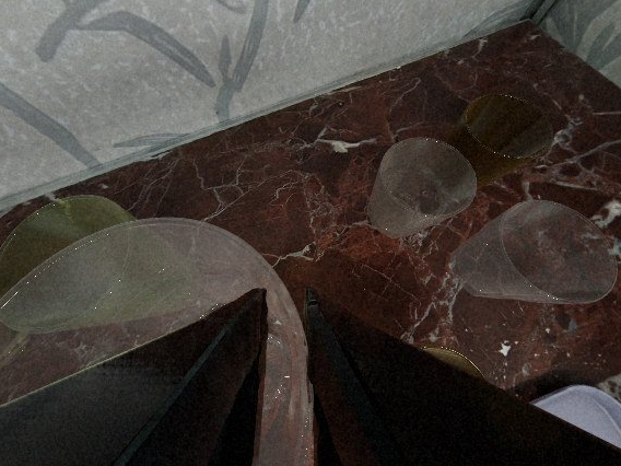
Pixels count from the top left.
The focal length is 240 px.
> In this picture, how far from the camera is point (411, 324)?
0.27 m
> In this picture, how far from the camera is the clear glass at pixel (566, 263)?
0.23 m
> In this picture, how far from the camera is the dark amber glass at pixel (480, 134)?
0.28 m
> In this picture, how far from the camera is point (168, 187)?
0.31 m
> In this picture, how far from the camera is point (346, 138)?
0.34 m
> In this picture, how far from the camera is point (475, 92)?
0.38 m
